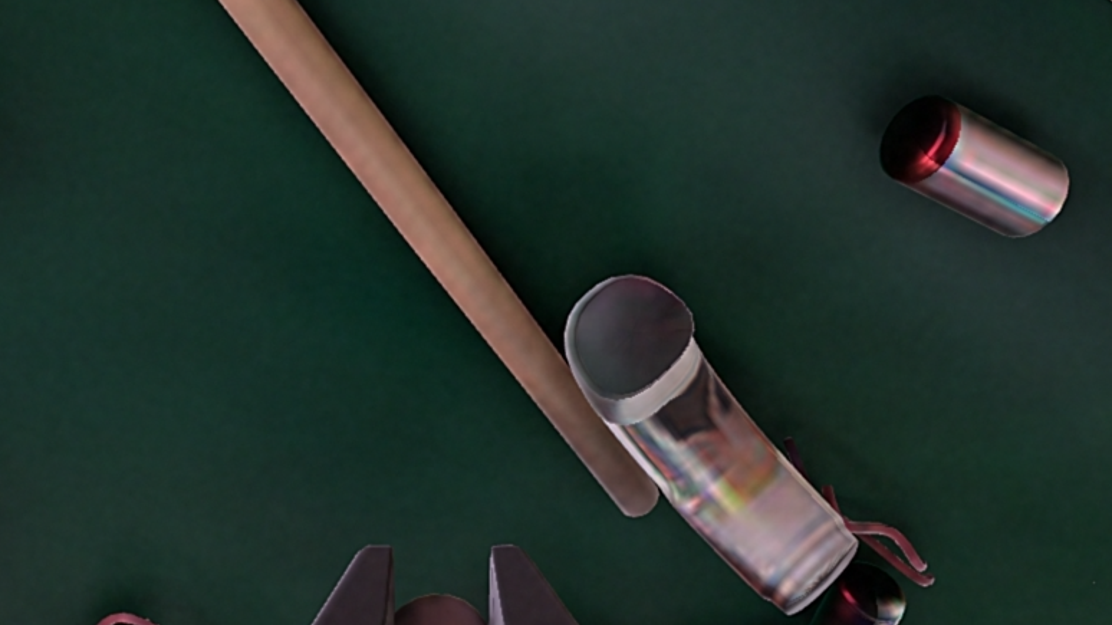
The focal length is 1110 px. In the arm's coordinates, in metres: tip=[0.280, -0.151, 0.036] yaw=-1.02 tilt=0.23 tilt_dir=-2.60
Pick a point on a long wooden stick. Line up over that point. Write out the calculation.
Long wooden stick: at (349, 108)
Spot straight below the gripper: (437, 297)
Gap right in the image ≈ -0.010 m
Gap up in the image ≈ 0.034 m
Image right, in the arm's axes = (cos(yaw), sin(yaw)) = (cos(-1.02), sin(-1.02)) = (0.523, -0.852)
Image up, in the arm's axes = (-sin(yaw), cos(yaw)) = (0.852, 0.523)
Move = gap right × image right + gap up × image up = -0.010 × (0.523, -0.852) + 0.034 × (0.852, 0.523) = (0.024, 0.026) m
Target = tip + move = (0.280, -0.151) + (0.024, 0.026) = (0.304, -0.125) m
Distance to move = √(0.024² + 0.026²) = 0.035 m
Lined up to begin with (within 0.02 m)? 0.035 ≥ 0.02, so no
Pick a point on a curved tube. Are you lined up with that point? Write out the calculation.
Curved tube: at (763, 539)
Spot straight below the gripper: (437, 297)
Gap right in the image ≈ 0.041 m
Gap up in the image ≈ -0.023 m
Image right, in the arm's axes = (cos(yaw), sin(yaw)) = (cos(-1.02), sin(-1.02)) = (0.523, -0.852)
Image up, in the arm's axes = (-sin(yaw), cos(yaw)) = (0.852, 0.523)
Move = gap right × image right + gap up × image up = 0.041 × (0.523, -0.852) + (-0.023) × (0.852, 0.523) = (0.002, -0.047) m
Target = tip + move = (0.280, -0.151) + (0.002, -0.047) = (0.282, -0.198) m
Distance to move = √(0.002² + (-0.047)²) = 0.047 m
Lined up (within 0.02 m)? 0.047 ≥ 0.02, so no
